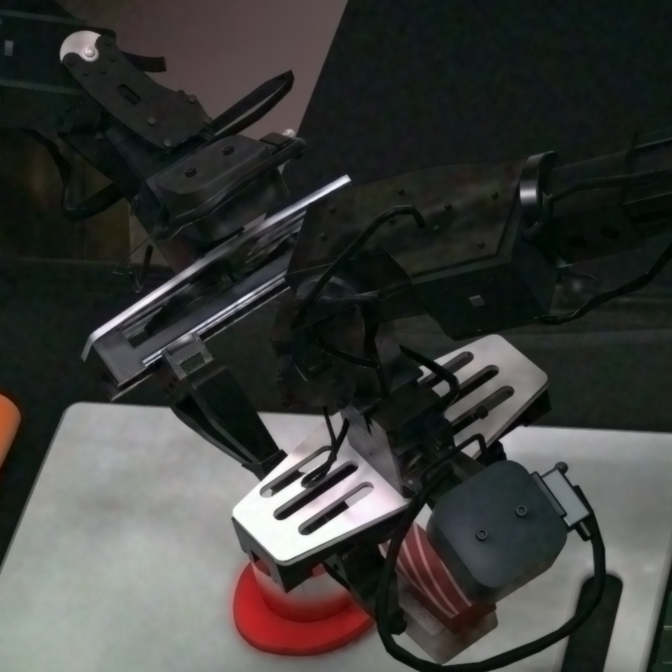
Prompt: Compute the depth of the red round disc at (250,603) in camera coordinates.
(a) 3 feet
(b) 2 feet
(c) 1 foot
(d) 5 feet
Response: d

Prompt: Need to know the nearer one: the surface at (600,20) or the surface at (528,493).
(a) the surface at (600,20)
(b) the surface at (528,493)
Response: b

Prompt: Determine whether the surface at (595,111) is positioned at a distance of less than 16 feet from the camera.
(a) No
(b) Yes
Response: b

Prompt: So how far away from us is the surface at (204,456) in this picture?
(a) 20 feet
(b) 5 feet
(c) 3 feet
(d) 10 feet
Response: b

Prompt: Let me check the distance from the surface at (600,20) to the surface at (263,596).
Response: 2 feet

